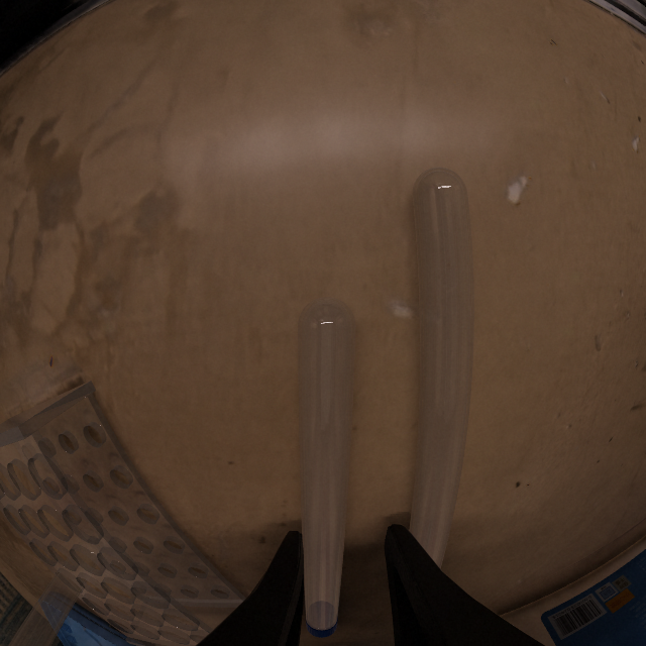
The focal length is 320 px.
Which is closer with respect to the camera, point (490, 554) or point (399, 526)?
point (399, 526)

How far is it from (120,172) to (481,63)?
118 millimetres

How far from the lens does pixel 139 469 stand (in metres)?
0.10

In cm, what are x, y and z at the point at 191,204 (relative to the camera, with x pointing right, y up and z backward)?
(-3.6, 3.2, -7.7)

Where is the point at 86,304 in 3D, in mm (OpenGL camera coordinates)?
(-77, 6, -83)

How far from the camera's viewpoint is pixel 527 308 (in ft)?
0.27

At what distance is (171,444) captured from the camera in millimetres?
92

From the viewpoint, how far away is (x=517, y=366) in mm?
87

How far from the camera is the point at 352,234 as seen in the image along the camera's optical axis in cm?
7.9

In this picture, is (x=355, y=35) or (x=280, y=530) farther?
(x=280, y=530)

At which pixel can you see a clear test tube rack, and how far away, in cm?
[191,615], 7.4 cm

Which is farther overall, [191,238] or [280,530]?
[280,530]

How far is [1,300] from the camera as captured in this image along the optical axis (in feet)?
0.27

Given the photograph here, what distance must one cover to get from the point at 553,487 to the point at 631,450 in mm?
59

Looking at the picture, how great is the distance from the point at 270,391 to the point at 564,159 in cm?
12.1

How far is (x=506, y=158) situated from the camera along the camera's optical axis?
74 millimetres

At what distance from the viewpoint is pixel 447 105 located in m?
0.07

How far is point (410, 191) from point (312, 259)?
1.27 inches
